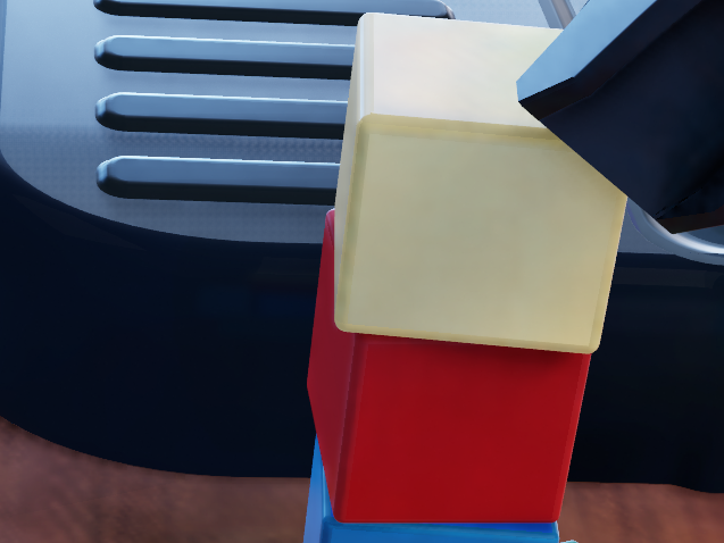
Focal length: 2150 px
<question>Depth check: which is nearer the camera, the point at [513, 308] or the point at [31, 140]? Answer in a sentence.</question>
<answer>That's the point at [513, 308].</answer>
<question>Estimate the camera's range to the point at [376, 214]. Answer in a sentence.</question>
<answer>It's 24.3 centimeters away.</answer>
<question>The point at [499, 159] is how far from the point at [66, 325]? Tell me briefly.</question>
<answer>Close to 13.7 centimeters.</answer>
<question>Is it the case that the point at [499, 159] is closer to the camera than the point at [209, 501]?</question>
<answer>Yes.</answer>
<question>How far do you reckon the point at [31, 140] is from the point at [513, 308]? Tell me briefly.</question>
<answer>About 15.0 centimeters, straight-line.</answer>
